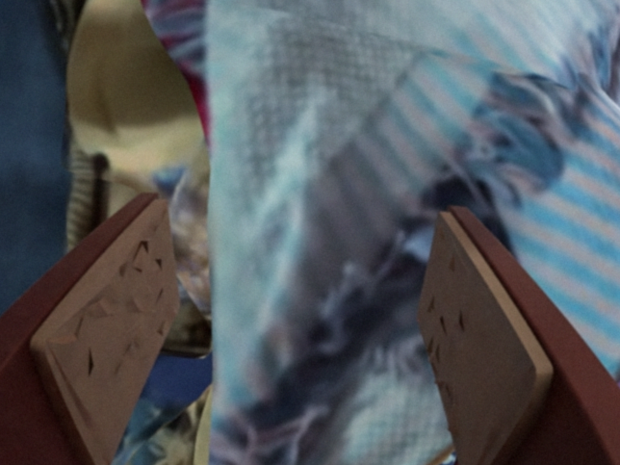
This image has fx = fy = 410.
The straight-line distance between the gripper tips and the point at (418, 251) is 4.5 centimetres.
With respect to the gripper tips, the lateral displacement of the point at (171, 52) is 3.4 centimetres left.
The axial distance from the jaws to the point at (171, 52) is 4.1 centimetres.
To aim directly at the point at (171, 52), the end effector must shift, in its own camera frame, up.
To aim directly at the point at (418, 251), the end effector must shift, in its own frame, down.
